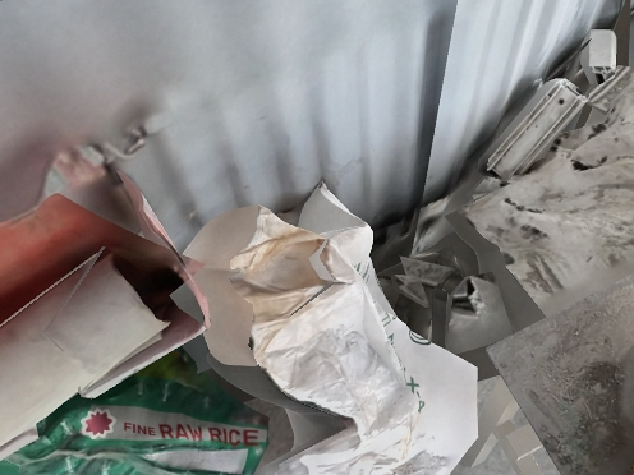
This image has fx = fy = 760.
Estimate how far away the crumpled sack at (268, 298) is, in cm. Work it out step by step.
Real size: about 18.8 cm
Endpoints: (245, 207), (281, 349)
Size in pixels = sqrt((281 - 245)^2 + (349 - 207)^2) = 146 px
Depth = focal length * real size / size in pixels = 760 * 18.8 / 146 = 97.9 cm
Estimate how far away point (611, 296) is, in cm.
102.2
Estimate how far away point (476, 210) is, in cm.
141.0
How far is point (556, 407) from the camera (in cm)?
96.2
